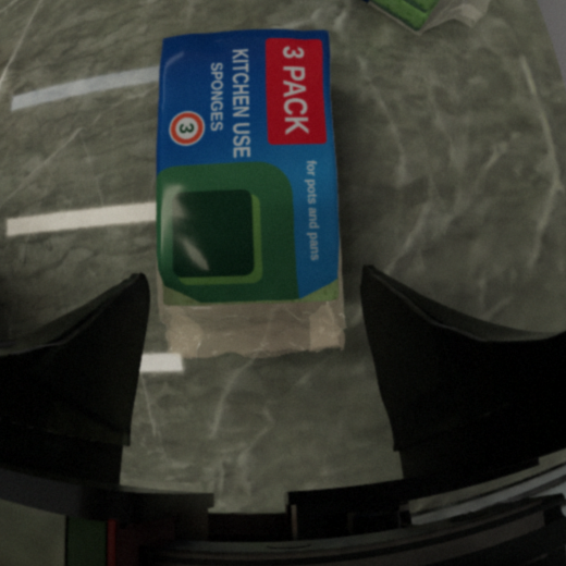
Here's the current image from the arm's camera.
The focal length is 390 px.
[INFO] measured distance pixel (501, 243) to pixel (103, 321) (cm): 22.1
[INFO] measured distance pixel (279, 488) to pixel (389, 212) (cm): 17.7
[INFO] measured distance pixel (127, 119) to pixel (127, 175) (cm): 3.5
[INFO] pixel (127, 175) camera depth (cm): 20.0
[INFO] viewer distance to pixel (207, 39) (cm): 14.3
